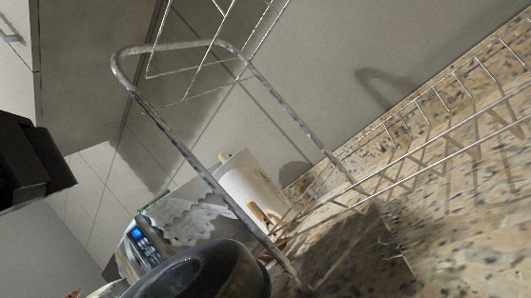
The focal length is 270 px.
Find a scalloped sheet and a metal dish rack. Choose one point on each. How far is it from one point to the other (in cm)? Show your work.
Scalloped sheet: pixel (179, 201), depth ≈ 68.5 cm
Metal dish rack: pixel (175, 45), depth ≈ 43.2 cm
Offset in the image plane ≈ 27.3 cm
Depth offset = 68.5 - 43.2 = 25.3 cm
Total distance = √(offset in the image plane² + depth offset²) = √(27.3² + 25.3²) = 37.2 cm
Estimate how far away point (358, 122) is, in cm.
62.3
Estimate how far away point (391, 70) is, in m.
0.543
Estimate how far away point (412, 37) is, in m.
0.502
